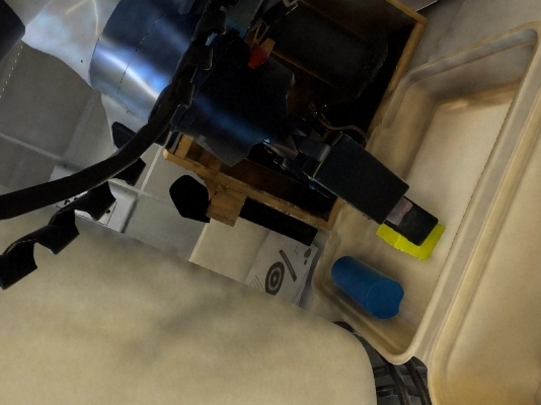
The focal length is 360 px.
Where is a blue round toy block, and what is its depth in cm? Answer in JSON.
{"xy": [369, 285], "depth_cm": 26.3}
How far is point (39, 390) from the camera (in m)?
0.141
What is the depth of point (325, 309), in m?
0.355
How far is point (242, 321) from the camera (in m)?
0.198
